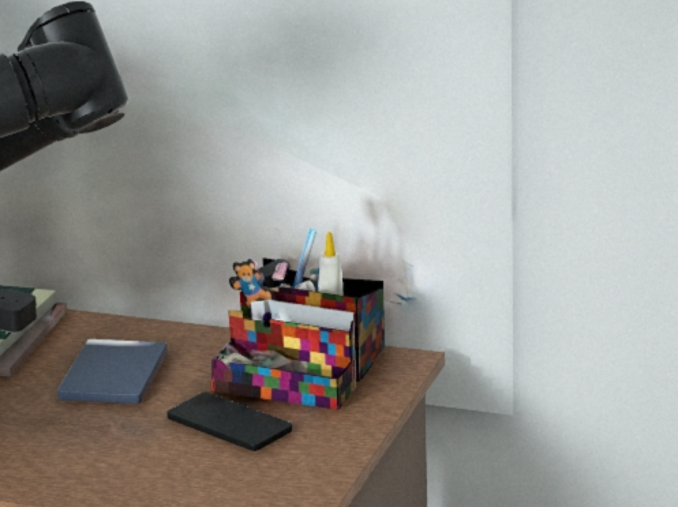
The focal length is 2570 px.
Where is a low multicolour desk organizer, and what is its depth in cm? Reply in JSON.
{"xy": [313, 356], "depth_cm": 311.1}
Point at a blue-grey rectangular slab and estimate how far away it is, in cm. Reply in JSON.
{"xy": [92, 375], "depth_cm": 315.0}
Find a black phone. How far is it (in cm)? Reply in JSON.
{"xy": [248, 421], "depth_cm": 302.4}
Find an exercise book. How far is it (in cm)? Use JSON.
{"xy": [10, 360], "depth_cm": 320.3}
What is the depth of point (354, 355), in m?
3.094
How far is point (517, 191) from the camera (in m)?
3.106
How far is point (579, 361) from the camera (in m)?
3.166
